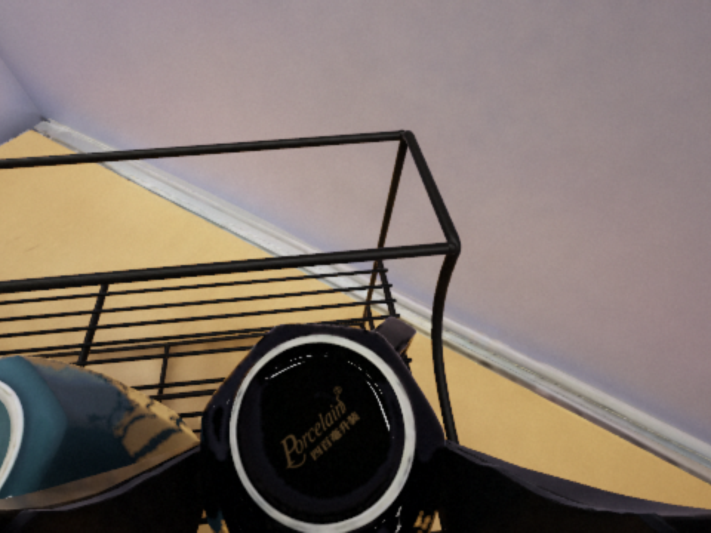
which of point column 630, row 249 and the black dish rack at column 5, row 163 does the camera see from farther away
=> point column 630, row 249
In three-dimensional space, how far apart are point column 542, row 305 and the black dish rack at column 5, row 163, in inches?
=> 15.9
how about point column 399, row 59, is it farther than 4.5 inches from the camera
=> Yep
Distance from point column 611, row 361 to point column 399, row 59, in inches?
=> 12.9
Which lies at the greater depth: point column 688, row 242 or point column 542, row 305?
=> point column 542, row 305
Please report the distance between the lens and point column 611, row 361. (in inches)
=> 13.9
